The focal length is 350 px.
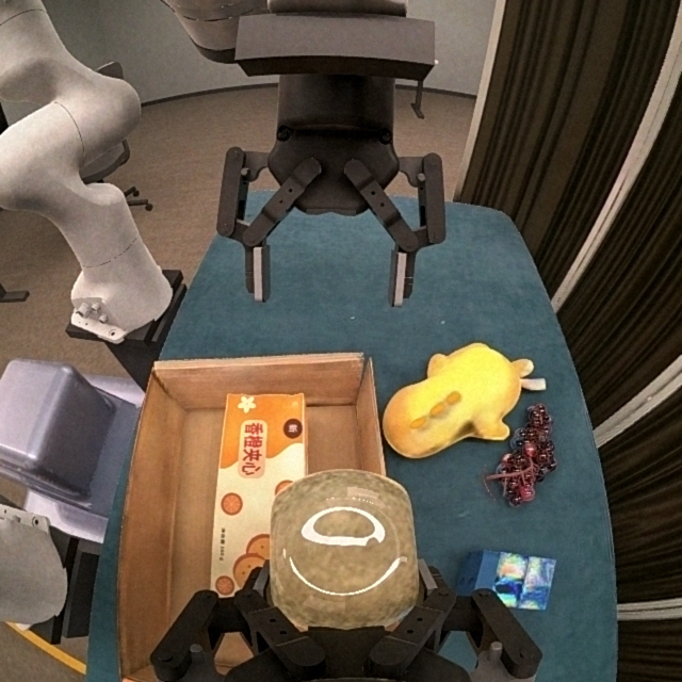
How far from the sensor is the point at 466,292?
617 millimetres

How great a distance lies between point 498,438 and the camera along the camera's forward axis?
0.411 meters

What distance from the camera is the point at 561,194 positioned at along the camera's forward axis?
0.830 m

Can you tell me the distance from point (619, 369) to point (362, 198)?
2.863ft

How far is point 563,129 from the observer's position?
699mm

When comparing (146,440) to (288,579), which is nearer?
(288,579)

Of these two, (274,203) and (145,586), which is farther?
(145,586)

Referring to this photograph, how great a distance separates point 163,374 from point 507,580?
0.456 metres

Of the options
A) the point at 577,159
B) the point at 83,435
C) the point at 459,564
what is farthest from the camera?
the point at 577,159

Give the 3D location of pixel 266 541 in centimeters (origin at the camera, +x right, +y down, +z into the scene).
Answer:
(-6.6, 17.8, 27.2)

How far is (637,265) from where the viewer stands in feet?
2.100

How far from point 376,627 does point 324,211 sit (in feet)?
0.729

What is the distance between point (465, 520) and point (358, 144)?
0.417m

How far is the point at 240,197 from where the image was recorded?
209mm

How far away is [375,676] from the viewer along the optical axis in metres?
0.077

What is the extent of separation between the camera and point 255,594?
13.0 centimetres

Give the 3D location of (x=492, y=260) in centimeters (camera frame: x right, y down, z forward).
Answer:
(31.9, -16.9, 67.9)
